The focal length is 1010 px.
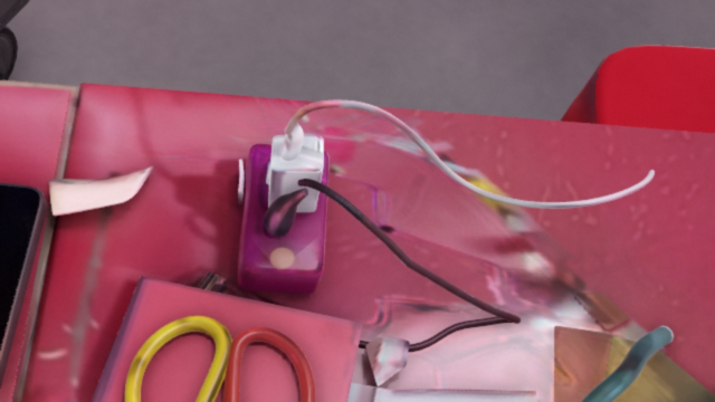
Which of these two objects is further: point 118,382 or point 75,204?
point 75,204

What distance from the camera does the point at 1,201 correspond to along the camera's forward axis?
0.672 meters

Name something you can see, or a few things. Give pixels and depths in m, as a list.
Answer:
- pinkish white scrap [391, 348]: 0.652 m
- cream curved scrap [67, 195]: 0.679 m
- teal curved tube [622, 380]: 0.632 m

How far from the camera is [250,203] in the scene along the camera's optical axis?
2.206 feet

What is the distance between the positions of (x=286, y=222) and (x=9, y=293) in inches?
7.19

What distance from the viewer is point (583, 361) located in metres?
0.676

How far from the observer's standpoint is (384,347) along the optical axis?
0.652 meters

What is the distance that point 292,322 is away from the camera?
65.1 cm

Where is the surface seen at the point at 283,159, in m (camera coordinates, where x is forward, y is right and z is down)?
(0.628, -0.046, -0.026)

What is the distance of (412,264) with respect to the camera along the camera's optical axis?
626 mm

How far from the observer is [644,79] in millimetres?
1107

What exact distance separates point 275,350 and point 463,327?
0.128 m

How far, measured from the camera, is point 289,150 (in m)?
0.618

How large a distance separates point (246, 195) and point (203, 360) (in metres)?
0.124

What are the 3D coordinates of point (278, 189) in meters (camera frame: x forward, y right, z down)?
(0.643, -0.050, -0.008)

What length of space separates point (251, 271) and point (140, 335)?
0.266 ft

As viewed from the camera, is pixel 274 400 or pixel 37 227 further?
pixel 37 227
